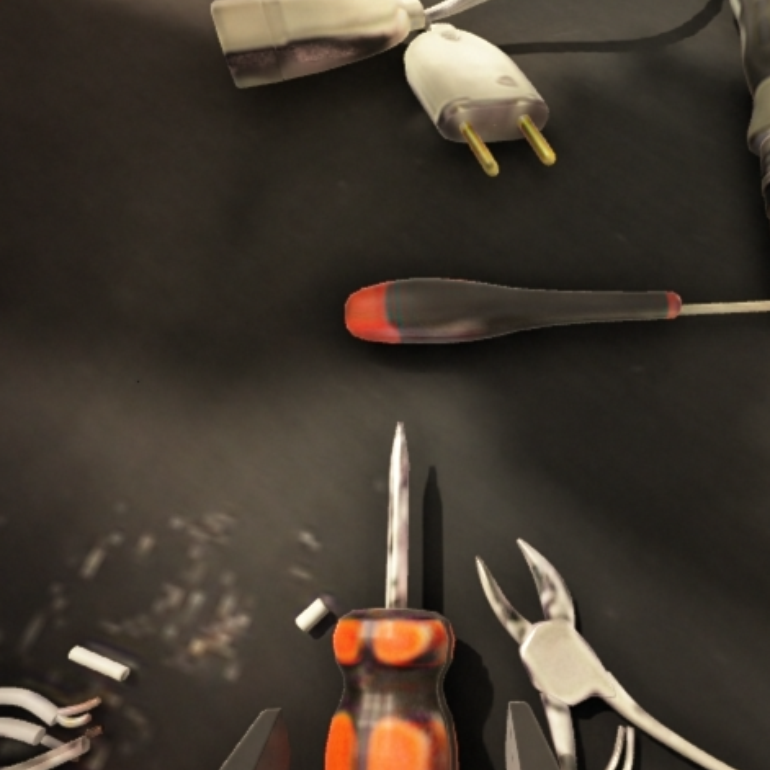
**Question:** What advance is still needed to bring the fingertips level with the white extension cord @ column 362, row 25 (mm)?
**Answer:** That'd be 128 millimetres.

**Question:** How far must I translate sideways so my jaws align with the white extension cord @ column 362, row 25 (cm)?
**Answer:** Approximately 1.5 centimetres left.

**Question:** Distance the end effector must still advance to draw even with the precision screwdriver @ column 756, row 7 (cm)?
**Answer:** Something like 15.1 centimetres.

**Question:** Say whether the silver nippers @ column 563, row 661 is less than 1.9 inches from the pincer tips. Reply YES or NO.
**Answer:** YES

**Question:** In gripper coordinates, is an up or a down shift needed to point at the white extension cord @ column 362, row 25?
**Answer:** Go up.

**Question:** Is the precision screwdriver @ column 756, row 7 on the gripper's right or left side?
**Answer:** I'm going with right.

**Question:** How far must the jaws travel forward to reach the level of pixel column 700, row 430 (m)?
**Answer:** 0.058 metres in the pointing direction.

